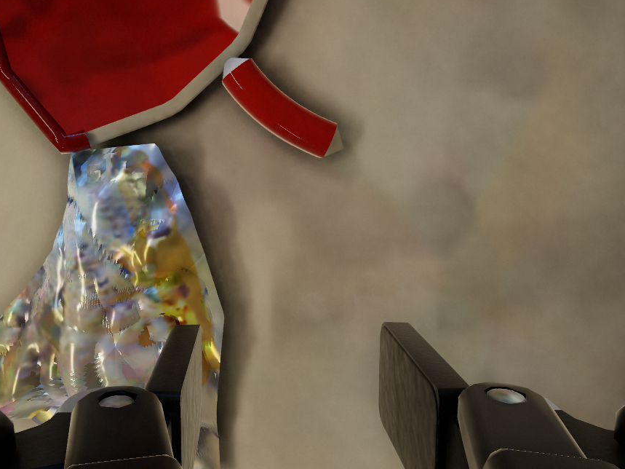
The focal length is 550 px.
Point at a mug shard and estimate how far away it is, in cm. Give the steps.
Position in the image: (297, 126)
Endpoints: (224, 67), (335, 152)
Apparent size = √((335 − 224)² + (152 − 67)²) = 140 px
True size ≈ 3.3 cm
Depth = focal length × true size ÷ apparent size = 550 × 3.3 ÷ 140 = 13.0 cm
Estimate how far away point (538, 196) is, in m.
0.148
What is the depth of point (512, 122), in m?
0.145
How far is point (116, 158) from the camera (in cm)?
13.2
